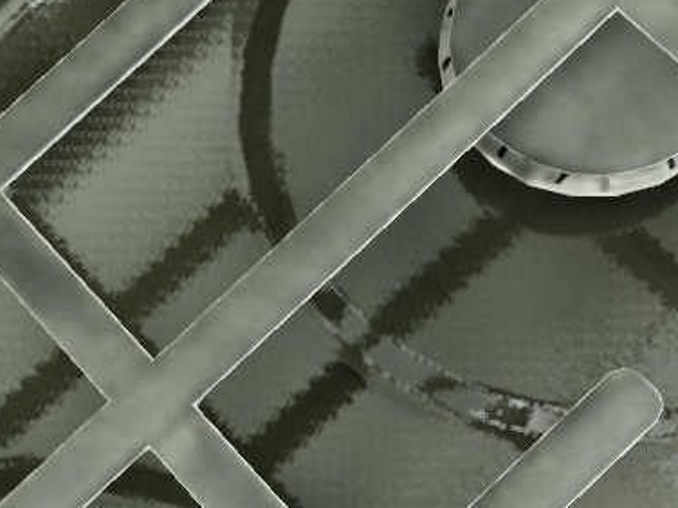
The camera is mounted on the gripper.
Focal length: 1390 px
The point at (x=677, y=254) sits 28.1cm from the camera.
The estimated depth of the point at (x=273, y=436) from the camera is 28.1cm.
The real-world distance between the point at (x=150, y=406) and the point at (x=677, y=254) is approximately 11.6cm.
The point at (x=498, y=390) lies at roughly 27.6cm from the camera.
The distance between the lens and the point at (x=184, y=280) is 29.0cm.
